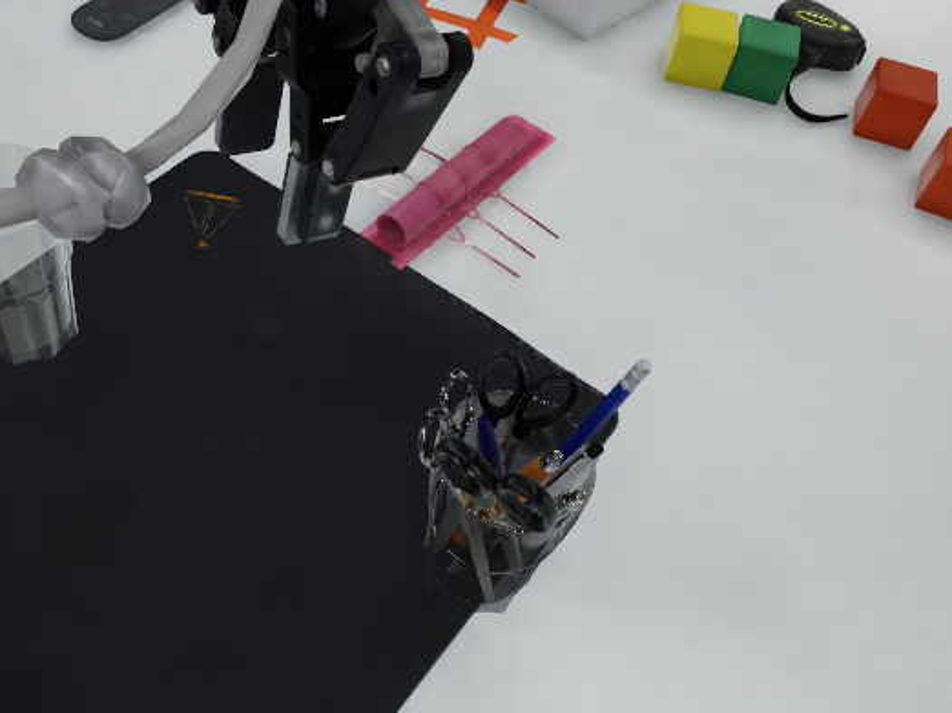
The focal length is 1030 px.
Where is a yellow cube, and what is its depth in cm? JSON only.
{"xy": [693, 35], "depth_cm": 85.9}
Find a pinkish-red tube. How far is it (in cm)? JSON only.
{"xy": [409, 234], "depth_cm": 71.9}
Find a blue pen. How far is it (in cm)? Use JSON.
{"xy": [597, 422], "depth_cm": 48.2}
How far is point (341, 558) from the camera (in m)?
0.574
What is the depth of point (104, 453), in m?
0.601
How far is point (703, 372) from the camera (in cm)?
69.2
